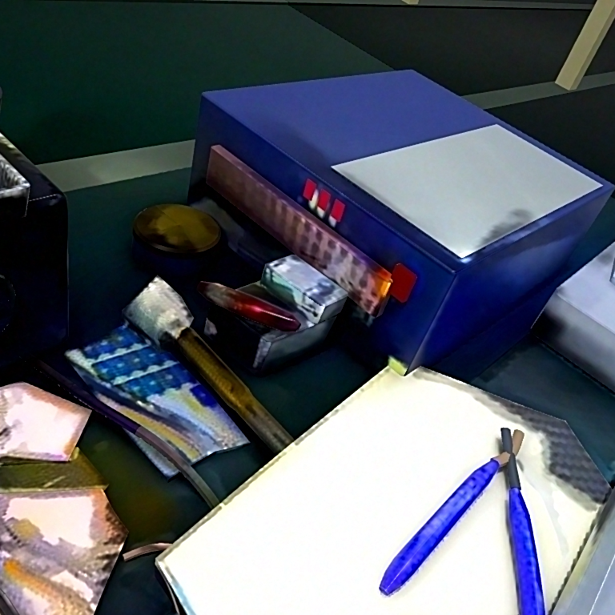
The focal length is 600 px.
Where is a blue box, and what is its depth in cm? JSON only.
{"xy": [276, 198], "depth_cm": 38.9}
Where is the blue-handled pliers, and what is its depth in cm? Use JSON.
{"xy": [480, 478], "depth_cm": 32.1}
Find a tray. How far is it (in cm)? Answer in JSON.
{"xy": [601, 562], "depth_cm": 25.1}
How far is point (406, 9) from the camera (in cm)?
119.4
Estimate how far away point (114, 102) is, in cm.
58.2
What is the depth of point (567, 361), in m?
0.46
